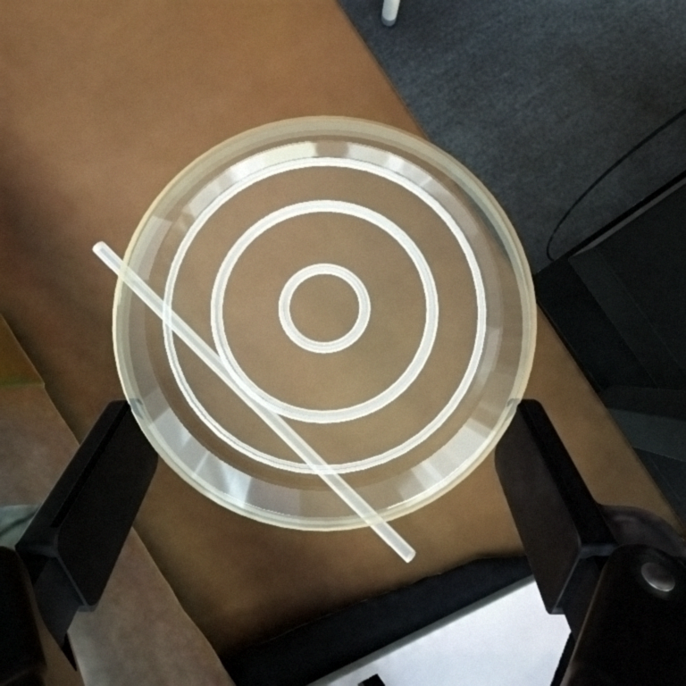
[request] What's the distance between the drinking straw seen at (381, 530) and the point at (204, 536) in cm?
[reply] about 7.7 centimeters
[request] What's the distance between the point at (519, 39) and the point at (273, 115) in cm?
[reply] about 96.0 centimeters
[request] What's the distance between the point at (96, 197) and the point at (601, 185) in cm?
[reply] about 97.8 centimeters
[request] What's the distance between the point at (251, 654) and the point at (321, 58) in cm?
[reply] about 26.3 centimeters
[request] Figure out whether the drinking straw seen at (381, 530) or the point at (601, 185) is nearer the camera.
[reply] the drinking straw seen at (381, 530)
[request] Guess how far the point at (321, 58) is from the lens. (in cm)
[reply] about 21.5 centimeters
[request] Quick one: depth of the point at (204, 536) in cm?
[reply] about 20.5 centimeters
